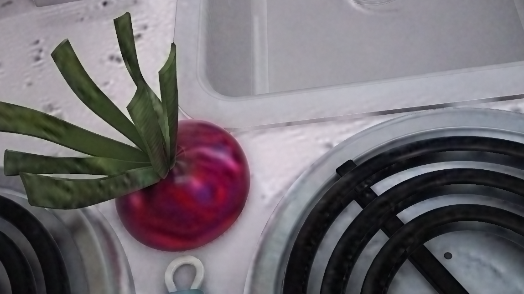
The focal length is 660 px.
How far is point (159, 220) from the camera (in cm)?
21.1
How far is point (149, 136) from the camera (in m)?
0.171
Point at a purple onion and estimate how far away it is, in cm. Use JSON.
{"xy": [172, 168], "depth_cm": 21.2}
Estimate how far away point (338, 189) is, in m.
0.197
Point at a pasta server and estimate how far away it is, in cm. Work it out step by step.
Location: (199, 276)
Edges: (164, 274), (204, 274)
Apparent span = 204 − 164 = 40 px
Physical span ≈ 1.3 cm
Distance from the camera = focal length × physical span ÷ apparent span = 660 × 1.3 ÷ 40 = 21.4 cm
